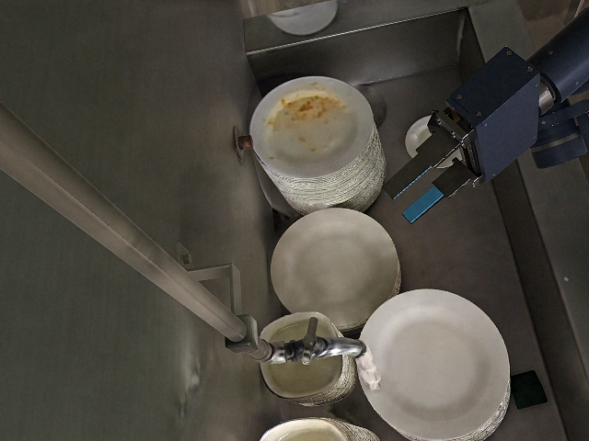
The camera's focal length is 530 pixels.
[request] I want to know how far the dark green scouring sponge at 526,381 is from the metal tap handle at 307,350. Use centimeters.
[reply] 60.1 centimeters
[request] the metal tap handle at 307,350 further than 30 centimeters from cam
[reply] Yes
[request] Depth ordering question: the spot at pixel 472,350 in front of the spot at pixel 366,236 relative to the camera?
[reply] Yes
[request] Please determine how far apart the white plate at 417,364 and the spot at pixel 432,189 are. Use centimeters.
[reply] 41.4 centimeters
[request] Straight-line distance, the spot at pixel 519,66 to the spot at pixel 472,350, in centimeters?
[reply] 56.5 centimeters
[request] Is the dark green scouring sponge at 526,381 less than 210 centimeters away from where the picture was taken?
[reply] Yes
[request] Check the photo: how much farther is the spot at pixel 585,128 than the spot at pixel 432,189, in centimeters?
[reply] 16.8 centimeters
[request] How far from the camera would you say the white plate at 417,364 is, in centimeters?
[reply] 90.9 centimeters
